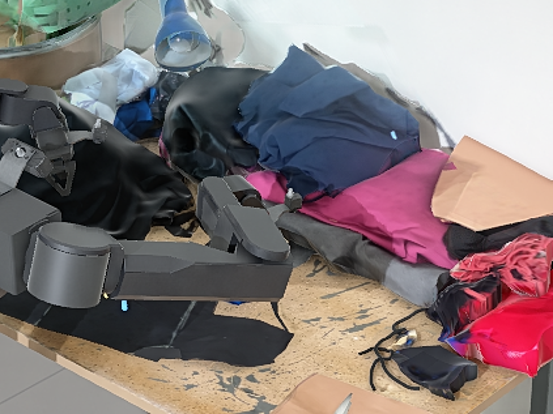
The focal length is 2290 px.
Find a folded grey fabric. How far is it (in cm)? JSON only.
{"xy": [432, 277], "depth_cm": 421.6}
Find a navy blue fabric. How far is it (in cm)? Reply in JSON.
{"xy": [337, 144], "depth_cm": 440.1}
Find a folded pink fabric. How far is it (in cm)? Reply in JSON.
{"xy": [387, 201], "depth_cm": 433.4}
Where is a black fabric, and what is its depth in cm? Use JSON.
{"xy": [212, 127], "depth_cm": 452.4}
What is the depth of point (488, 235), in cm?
424.1
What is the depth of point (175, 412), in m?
3.97
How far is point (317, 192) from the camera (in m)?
4.38
